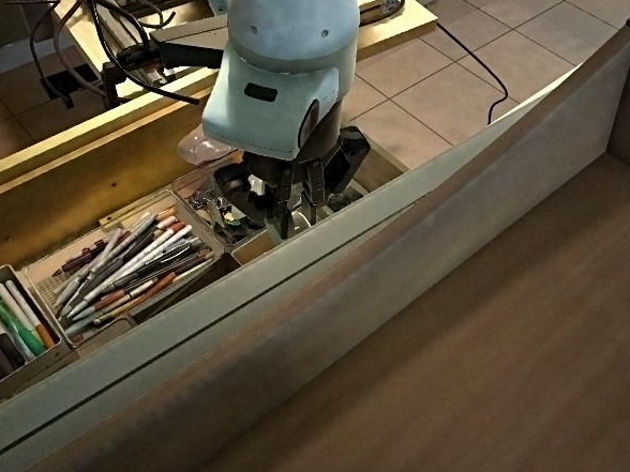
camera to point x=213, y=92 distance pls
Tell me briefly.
The camera is separated from point x=213, y=92 by 404 millimeters.

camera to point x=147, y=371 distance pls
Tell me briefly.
The camera is separated from point x=147, y=371 by 260 millimeters.

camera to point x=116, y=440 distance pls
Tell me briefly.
The camera is separated from point x=116, y=440 by 204 millimeters.

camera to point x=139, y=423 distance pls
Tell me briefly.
The camera is separated from point x=139, y=423 by 207 millimeters.

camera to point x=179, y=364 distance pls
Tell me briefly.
The camera is separated from point x=179, y=364 by 263 millimeters.

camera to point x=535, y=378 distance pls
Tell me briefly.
The camera is separated from point x=535, y=378 by 259 millimeters.

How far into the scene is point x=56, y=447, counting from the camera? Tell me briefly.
The picture puts point x=56, y=447 at a depth of 241 millimeters.

